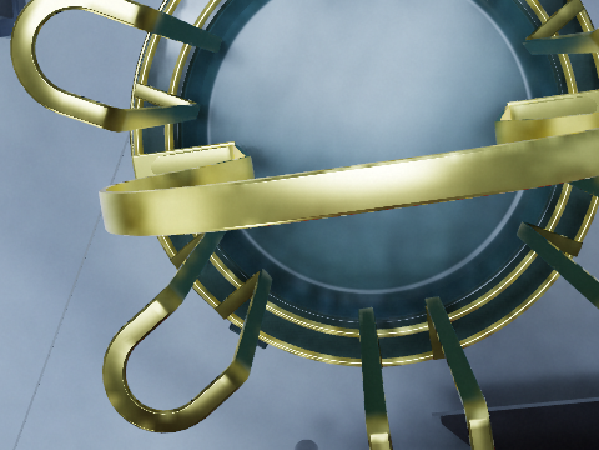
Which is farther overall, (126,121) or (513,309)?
(513,309)

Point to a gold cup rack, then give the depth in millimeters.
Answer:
(333, 145), 390 millimeters

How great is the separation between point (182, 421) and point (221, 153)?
142mm

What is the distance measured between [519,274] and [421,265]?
0.142 feet

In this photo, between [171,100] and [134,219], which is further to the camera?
[171,100]

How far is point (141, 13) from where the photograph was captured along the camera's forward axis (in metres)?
0.23

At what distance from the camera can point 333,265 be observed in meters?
0.40

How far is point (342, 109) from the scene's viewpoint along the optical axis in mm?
388

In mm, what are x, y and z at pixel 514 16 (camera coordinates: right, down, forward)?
(86, -83, 373)

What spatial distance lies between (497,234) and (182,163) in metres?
0.13

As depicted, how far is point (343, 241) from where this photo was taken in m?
0.40

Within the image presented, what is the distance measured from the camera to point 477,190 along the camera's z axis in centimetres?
18.2

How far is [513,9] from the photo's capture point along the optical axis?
37.1cm

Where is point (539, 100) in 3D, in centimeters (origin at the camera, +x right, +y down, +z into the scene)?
(9.2, -4.8, 35.9)

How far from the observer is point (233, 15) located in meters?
0.38

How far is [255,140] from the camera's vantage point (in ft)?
1.28

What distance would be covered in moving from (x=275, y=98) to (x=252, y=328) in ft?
0.42

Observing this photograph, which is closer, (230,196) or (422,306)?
(230,196)
